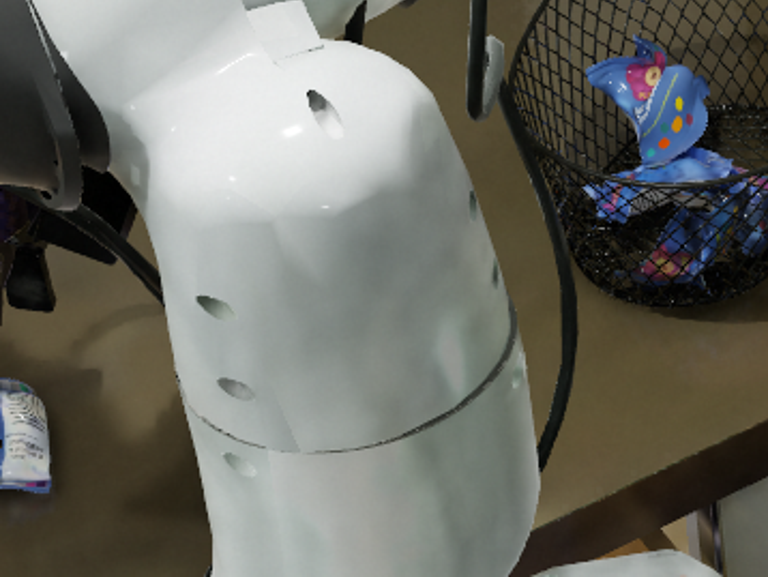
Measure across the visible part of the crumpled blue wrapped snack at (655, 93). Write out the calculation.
Real span ~ 5.5 cm
Edges: (631, 55), (690, 147)
Span in the image = sqrt((690 - 631)**2 + (147 - 55)**2) = 109 px
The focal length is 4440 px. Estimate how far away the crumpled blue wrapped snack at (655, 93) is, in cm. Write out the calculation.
Depth = focal length * real span / span in the image = 4440 * 5.5 / 109 = 224.0 cm
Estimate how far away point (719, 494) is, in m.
2.14
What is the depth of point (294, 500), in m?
1.42
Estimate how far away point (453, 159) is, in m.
1.40
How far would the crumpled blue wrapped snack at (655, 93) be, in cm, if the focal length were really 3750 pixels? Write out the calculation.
Depth = focal length * real span / span in the image = 3750 * 5.5 / 109 = 189.2 cm
